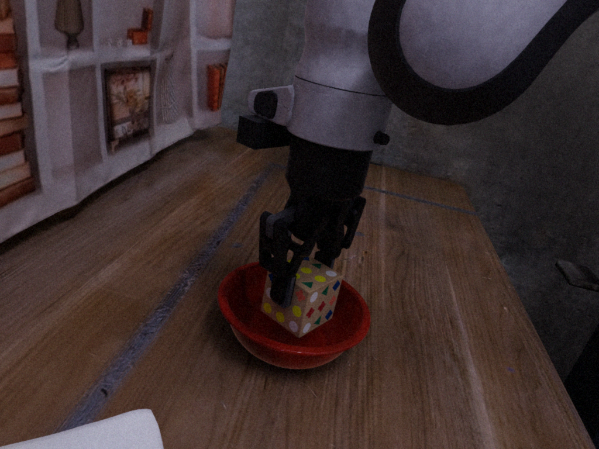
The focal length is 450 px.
how far away is pixel (168, 194) from the camera in this shot
Approximately 79.4 cm
Estimate the true distance between pixel (26, 400) and pixel (168, 194).
Approximately 46.7 cm
From where the camera sits, does pixel (523, 234) lie nearer than pixel (26, 400)? Answer yes or no.
No
Does the camera see pixel (258, 168) from a shorter distance than pixel (560, 281)? Answer yes or no.
Yes
the depth at pixel (467, 156)?
Approximately 119.7 cm
Please report the distance between the lens and pixel (431, 391).
Approximately 47.5 cm
